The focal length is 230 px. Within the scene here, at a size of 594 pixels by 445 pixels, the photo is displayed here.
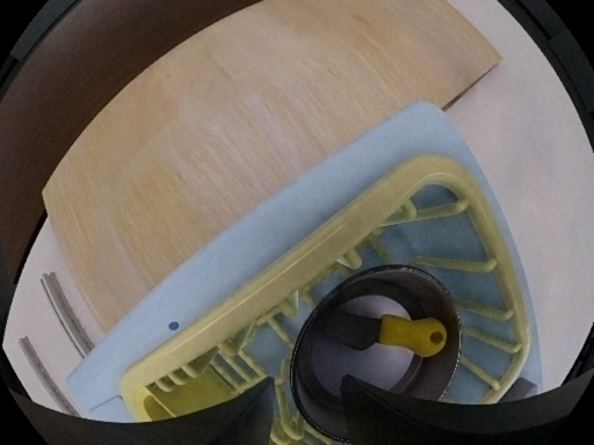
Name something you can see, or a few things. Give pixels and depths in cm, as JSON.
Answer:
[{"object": "yellow dish rack", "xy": [357, 218], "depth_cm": 6.6}]

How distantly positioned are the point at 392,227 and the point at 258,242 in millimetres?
100

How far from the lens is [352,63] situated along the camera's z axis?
17.0 cm

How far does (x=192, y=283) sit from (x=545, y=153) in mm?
457

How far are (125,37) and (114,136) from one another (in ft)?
0.70

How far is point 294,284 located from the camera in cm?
6.5

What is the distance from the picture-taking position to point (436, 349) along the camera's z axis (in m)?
0.10

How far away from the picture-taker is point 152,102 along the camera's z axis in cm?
16.2

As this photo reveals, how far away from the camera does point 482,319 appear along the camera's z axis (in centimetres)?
9.9

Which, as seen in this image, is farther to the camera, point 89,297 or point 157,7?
point 157,7

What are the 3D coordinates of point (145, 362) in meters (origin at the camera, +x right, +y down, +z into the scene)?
(-0.058, 0.053, 0.063)

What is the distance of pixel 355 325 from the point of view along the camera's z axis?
0.11 metres

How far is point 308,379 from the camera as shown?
108mm

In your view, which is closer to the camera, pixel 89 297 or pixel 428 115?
pixel 428 115

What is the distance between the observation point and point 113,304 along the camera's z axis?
0.505 ft

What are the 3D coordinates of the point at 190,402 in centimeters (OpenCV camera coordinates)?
(-5.0, 8.5, 7.6)

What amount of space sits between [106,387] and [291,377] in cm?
9.9

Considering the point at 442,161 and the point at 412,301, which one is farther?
the point at 412,301
